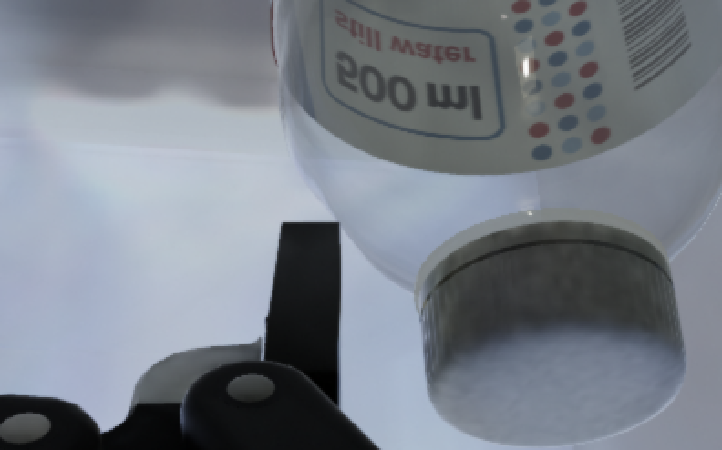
**The spot at [319, 419] further away than the spot at [462, 412]? Reply YES or NO.**
NO

**Please determine how far apart the spot at [462, 412] and the spot at [509, 266] are. Answer in m. No need to be exact. Number only.**
0.02

**0.3m: is the spot at [257, 348] farther than that from the camera? Reply YES or NO.**
NO

